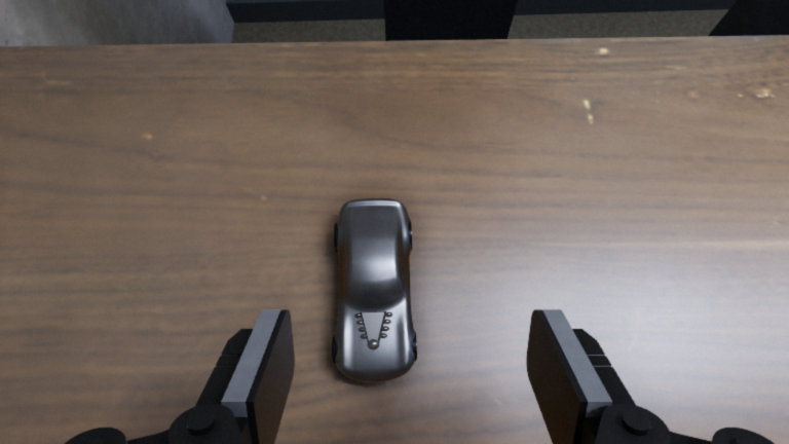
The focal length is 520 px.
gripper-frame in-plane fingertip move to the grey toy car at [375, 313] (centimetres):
left: 1.2, down: 2.5
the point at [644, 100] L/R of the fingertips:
right
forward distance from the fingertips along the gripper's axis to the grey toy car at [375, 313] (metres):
0.051
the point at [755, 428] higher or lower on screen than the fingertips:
lower
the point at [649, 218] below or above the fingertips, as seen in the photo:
above
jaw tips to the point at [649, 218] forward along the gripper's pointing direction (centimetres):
9.1
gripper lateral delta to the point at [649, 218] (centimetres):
right: 10.8
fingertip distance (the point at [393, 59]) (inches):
6.4
